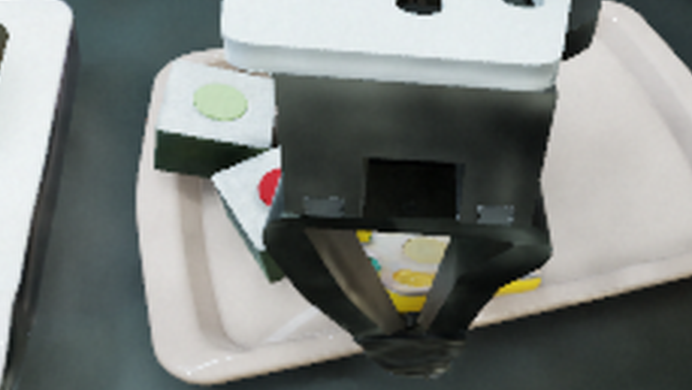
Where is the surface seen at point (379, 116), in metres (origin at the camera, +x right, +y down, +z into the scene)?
(0.005, -0.010, 0.084)

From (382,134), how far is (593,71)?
22.6 cm

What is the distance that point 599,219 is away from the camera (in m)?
0.229

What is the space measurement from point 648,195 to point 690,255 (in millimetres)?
36

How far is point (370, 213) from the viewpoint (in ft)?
0.382

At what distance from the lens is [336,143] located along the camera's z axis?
8.8 cm

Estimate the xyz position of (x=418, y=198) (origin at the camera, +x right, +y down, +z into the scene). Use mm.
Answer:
(13, 1, 113)

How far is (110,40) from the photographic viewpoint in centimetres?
31.9

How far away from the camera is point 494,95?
0.080 metres

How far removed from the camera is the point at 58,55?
0.854 feet

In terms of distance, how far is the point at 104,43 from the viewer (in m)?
0.318

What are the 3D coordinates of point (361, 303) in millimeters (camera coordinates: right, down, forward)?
(4, 23, 141)

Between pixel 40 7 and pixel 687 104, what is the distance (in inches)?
10.18

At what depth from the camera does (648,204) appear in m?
0.231

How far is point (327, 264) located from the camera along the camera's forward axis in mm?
128

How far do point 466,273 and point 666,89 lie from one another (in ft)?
0.603
